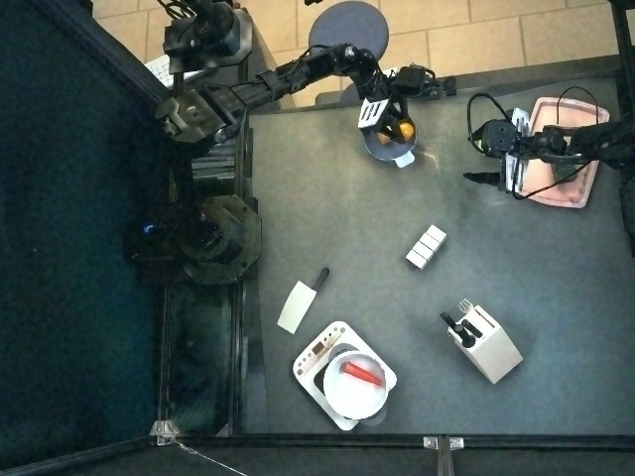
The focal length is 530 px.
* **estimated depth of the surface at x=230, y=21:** 4.1 ft
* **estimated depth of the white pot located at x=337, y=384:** 3.5 ft
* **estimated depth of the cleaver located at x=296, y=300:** 3.8 ft
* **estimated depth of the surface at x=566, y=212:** 3.6 ft
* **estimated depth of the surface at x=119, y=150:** 3.7 ft
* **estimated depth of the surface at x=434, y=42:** 6.8 ft
